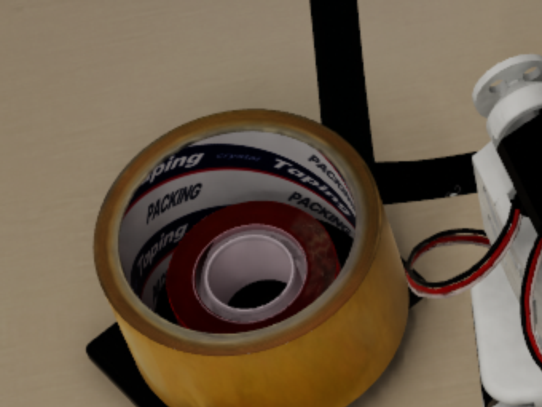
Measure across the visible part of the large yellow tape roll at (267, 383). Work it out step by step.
True span: about 8.9 cm
Opposite edges: (118, 325), (387, 217)
Span in the image = sqrt((387 - 118)^2 + (325 - 217)^2) = 290 px
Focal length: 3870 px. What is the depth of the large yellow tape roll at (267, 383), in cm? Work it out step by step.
Distance = focal length * true span / span in the image = 3870 * 8.9 / 290 = 118.8 cm
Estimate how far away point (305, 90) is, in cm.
129.4
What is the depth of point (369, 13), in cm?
130.7
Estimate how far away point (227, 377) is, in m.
1.19
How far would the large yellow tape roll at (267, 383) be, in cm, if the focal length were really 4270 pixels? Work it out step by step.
Distance = focal length * true span / span in the image = 4270 * 8.9 / 290 = 131.0 cm
